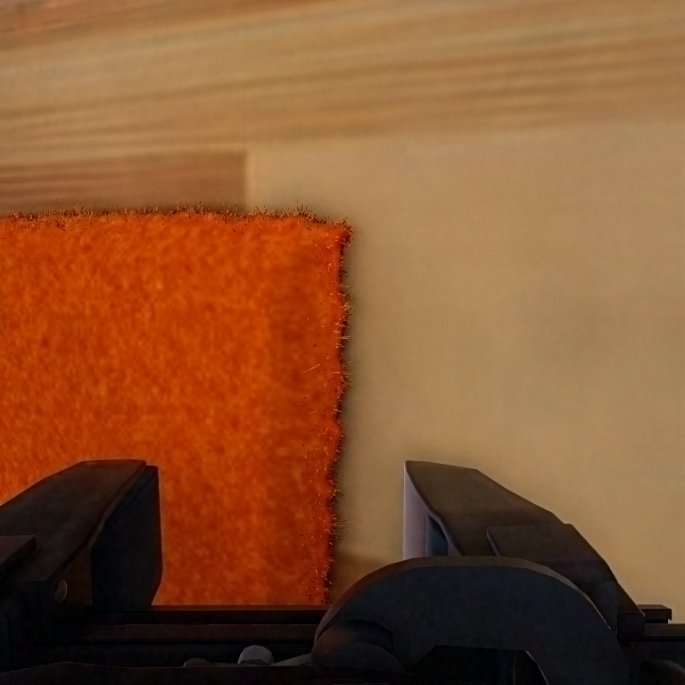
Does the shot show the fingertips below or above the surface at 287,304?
Below.
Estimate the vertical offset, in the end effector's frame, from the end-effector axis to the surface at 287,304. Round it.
Up: 4 centimetres.
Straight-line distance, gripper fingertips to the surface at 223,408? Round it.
4 centimetres.
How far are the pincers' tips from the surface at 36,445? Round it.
9 centimetres.
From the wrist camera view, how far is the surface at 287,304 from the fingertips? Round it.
5 centimetres.
